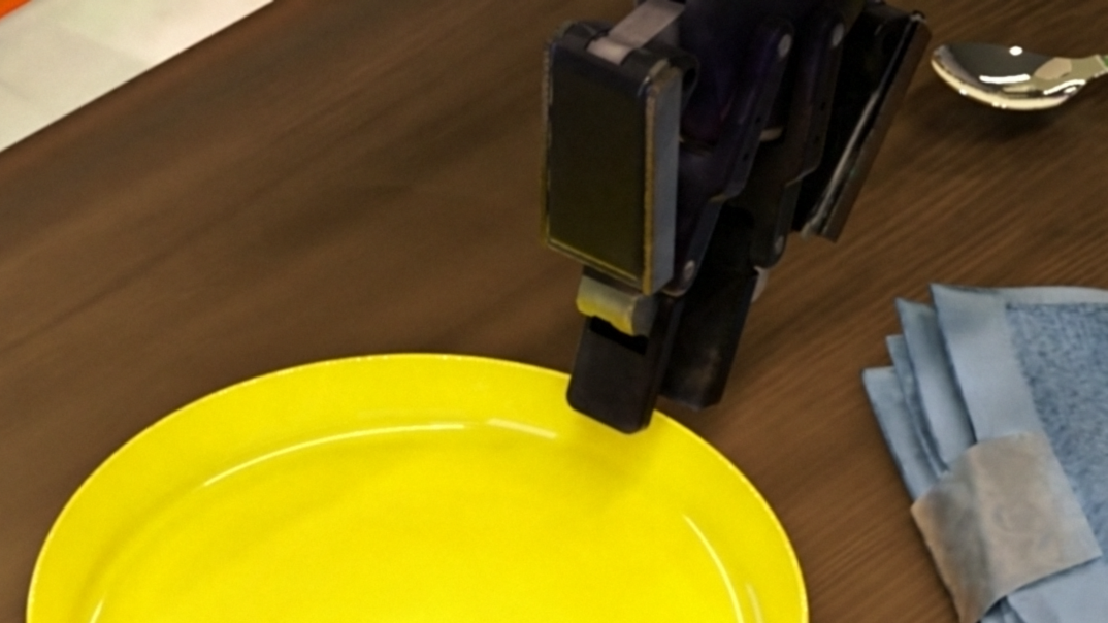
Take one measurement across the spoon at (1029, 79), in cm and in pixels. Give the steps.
True size ~ 4.3 cm
Edge pixels: (934, 70), (1084, 85)
Size in the image = sqrt((1084 - 934)**2 + (85 - 70)**2) = 151 px
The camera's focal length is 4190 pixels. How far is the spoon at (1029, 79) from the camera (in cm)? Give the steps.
Depth = focal length * true size / size in the image = 4190 * 4.3 / 151 = 119.3 cm
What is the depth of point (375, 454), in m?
1.050
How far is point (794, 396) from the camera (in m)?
1.073
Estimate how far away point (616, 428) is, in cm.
100.9
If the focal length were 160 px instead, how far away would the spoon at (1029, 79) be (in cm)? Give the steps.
Depth = focal length * true size / size in the image = 160 * 4.3 / 151 = 4.6 cm
